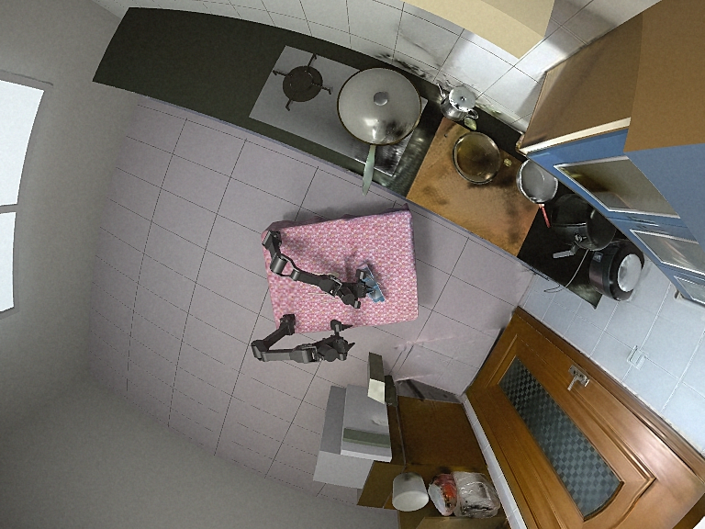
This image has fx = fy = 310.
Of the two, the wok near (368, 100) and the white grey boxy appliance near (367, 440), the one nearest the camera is the wok.
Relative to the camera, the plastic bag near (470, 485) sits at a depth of 150 centimetres.
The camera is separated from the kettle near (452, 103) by 111 centimetres.
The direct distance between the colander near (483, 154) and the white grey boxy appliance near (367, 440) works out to 175 centimetres.
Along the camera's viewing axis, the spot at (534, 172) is 127 centimetres out.
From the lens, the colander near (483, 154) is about 126 centimetres away.
